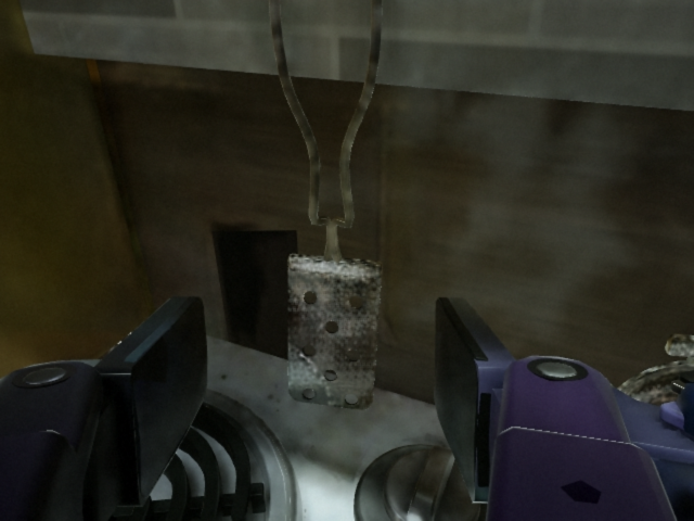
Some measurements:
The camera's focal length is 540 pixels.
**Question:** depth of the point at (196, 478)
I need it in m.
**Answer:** 0.21 m

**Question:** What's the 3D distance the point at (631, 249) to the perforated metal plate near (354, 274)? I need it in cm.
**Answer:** 9 cm

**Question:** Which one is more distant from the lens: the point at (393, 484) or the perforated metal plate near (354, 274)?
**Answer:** the point at (393, 484)

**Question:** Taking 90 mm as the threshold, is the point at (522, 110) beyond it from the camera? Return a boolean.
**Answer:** true

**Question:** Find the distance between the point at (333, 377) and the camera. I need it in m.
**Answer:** 0.26 m

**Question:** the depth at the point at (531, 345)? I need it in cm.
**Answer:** 21 cm

